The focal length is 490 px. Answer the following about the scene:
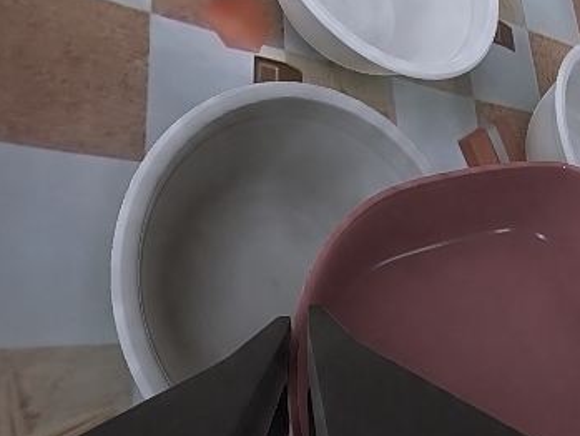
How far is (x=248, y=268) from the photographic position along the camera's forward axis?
0.20 m

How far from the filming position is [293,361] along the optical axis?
0.307 feet

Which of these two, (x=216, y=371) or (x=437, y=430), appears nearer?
(x=437, y=430)

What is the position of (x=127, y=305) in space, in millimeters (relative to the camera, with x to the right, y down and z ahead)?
(-43, 23, 133)

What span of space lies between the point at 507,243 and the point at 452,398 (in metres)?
0.12

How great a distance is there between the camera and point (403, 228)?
136 mm

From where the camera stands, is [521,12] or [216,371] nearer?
[216,371]

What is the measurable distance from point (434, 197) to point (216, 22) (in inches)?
5.64

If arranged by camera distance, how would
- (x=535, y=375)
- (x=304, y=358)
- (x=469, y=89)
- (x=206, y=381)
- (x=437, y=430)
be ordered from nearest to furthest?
(x=437, y=430), (x=206, y=381), (x=304, y=358), (x=535, y=375), (x=469, y=89)

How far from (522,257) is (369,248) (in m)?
0.06

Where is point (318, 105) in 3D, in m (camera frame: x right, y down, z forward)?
(0.011, -0.042, 0.180)

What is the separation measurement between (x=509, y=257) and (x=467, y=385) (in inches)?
1.84

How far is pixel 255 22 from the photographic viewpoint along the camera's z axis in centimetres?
23.2

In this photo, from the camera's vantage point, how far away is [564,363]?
0.504 feet

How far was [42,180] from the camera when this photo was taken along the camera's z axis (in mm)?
173

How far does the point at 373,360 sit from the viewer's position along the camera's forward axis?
0.06 m

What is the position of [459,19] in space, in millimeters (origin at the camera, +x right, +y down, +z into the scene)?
(91, -106, 253)

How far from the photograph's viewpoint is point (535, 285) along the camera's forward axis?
0.523 ft

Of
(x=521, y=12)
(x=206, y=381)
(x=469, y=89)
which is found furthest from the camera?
(x=521, y=12)

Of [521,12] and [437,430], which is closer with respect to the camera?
[437,430]

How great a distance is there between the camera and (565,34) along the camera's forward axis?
13.93 inches

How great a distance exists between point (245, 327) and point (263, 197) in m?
0.05
